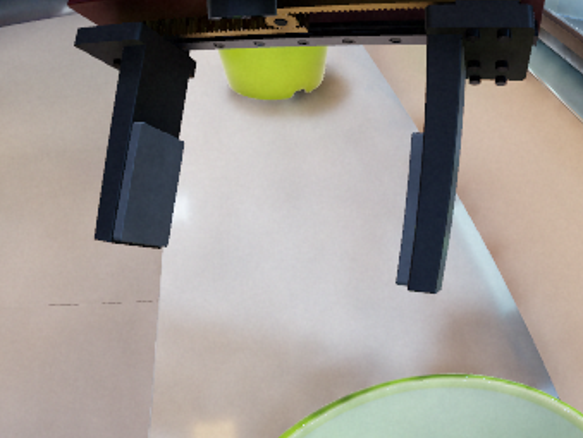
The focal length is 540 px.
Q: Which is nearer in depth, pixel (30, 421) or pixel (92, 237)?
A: pixel (30, 421)
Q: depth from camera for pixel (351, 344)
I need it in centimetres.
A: approximately 27.3 cm
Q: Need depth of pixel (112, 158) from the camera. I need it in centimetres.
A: approximately 15.5 cm
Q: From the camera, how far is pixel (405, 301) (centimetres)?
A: approximately 29.3 cm
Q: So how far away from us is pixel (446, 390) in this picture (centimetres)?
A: approximately 14.1 cm
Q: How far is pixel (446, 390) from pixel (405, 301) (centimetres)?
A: approximately 15.3 cm
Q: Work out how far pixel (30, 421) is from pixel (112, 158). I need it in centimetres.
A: approximately 110.9 cm
